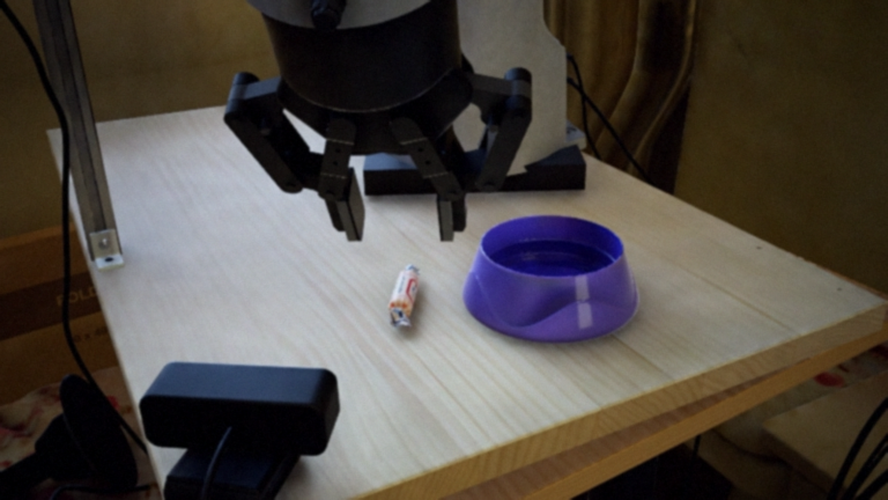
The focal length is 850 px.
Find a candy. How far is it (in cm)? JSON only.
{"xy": [404, 287], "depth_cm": 50.0}
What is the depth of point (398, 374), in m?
0.444
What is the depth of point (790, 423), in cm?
75.5
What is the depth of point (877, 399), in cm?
78.2
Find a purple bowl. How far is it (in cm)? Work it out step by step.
Pixel: (546, 282)
Edge pixels: (464, 279), (634, 279)
Size in pixels = 634 - 464 = 170 px
Real size ≈ 9.8 cm
Depth = focal length × real size / size in pixels = 850 × 9.8 / 170 = 49.0 cm
